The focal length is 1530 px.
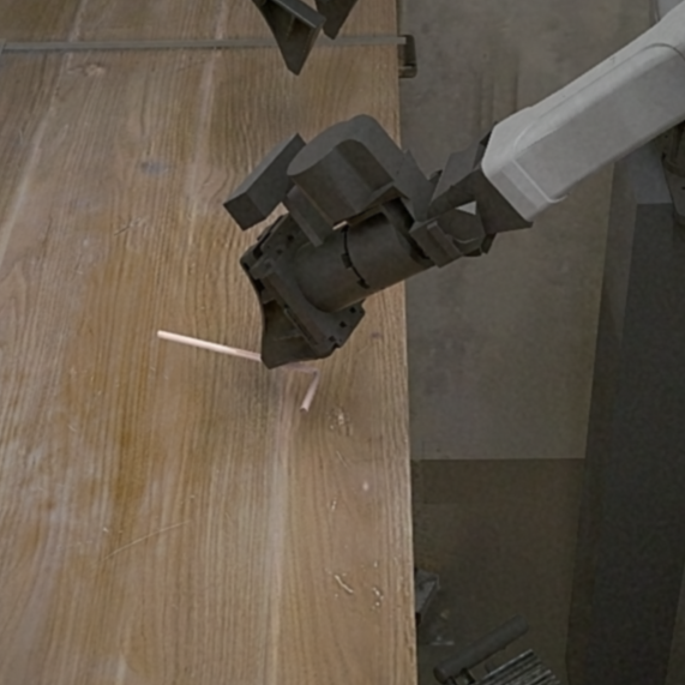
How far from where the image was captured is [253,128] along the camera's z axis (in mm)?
1649

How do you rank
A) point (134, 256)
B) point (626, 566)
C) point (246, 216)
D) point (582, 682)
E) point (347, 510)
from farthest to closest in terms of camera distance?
1. point (582, 682)
2. point (626, 566)
3. point (134, 256)
4. point (347, 510)
5. point (246, 216)

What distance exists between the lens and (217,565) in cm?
115.1

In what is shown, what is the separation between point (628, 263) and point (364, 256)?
0.55 metres

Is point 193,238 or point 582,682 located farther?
point 582,682

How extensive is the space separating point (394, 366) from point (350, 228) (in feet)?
0.76

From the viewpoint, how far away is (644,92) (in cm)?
97.5

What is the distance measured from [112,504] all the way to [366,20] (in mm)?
842

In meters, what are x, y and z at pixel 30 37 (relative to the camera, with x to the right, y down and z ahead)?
(-0.371, -0.362, 1.827)

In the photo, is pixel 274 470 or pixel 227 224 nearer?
pixel 274 470

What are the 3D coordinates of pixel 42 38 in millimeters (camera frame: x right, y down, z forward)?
(-356, -360, 1824)

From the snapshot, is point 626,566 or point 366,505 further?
point 626,566

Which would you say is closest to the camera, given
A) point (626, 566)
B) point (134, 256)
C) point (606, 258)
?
point (134, 256)

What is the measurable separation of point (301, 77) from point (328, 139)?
664mm

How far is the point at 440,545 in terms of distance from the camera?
7.727 feet

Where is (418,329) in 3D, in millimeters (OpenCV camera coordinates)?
(116, -20, 2344)

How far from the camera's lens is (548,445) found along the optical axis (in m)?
2.48

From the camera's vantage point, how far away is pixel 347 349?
1349mm

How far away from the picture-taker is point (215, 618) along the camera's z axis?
1.11 m

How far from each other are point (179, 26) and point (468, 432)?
2.992ft

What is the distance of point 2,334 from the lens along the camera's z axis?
4.528 ft

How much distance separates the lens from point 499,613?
7.360 feet

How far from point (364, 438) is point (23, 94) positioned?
69.5 centimetres
